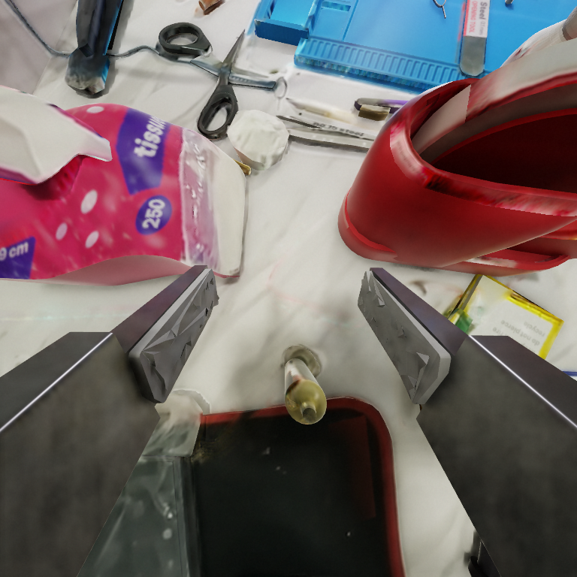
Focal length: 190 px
What two moves in the plane perpendicular to the gripper's axis would put the TCP in line with the black scissors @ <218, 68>?
1) 68 millimetres to the right and 132 millimetres up 2) 68 millimetres to the right and 132 millimetres down 3) 68 millimetres to the left and 132 millimetres up 4) 68 millimetres to the left and 132 millimetres down
3
In this wrist-cam shot, is the silver metal pry card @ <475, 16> right of the fingers?
1) Yes 2) No
1
Relative distance to fingertips: is the crumpled white tissue @ <261, 143> or the cylinder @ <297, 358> closer?
1) the cylinder 2) the crumpled white tissue
1
Estimate the distance from the fingertips to the silver tweezers.
1) 82 millimetres 2) 119 millimetres 3) 174 millimetres
3
Quick sanity check: is the spot at <231, 267> closer than 59 millimetres to the end effector tips?
1) Yes 2) No
2
Where does the spot at <137, 123> sit laterally compared with the fingertips?
1) 78 millimetres to the right 2) 78 millimetres to the left
2
